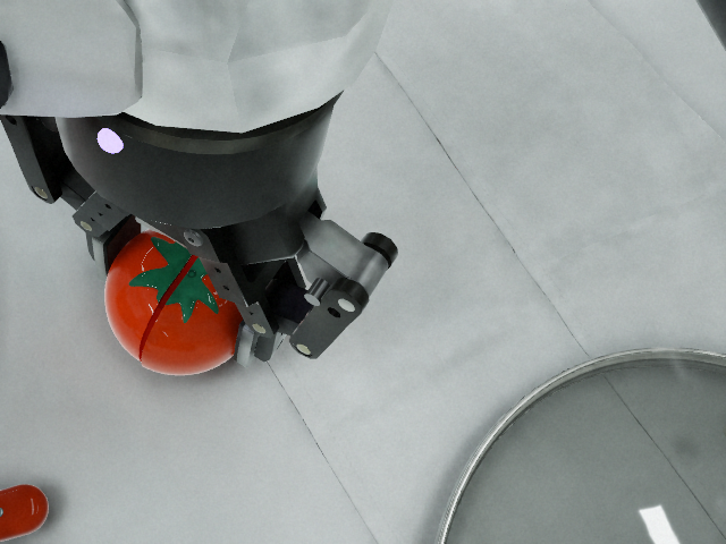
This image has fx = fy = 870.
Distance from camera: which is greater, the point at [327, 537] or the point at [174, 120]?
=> The point at [327, 537]
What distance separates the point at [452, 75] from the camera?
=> Approximately 45 cm
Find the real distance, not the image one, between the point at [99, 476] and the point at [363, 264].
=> Approximately 14 cm
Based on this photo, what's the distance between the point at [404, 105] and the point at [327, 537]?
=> Approximately 22 cm
